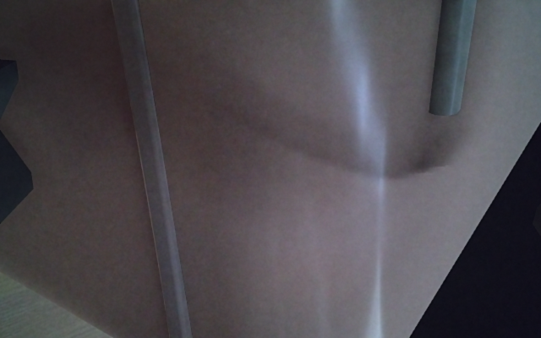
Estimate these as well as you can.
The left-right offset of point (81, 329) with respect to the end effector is 4 in to the left.
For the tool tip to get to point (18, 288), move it 4 in to the left, 4 in down and 3 in forward.
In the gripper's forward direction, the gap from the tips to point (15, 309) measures 3 in.
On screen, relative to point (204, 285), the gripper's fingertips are higher.
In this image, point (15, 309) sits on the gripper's left.
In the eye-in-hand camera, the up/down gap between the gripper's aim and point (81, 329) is 6 in down.
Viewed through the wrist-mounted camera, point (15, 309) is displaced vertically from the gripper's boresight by 4 in down.
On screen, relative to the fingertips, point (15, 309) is lower.
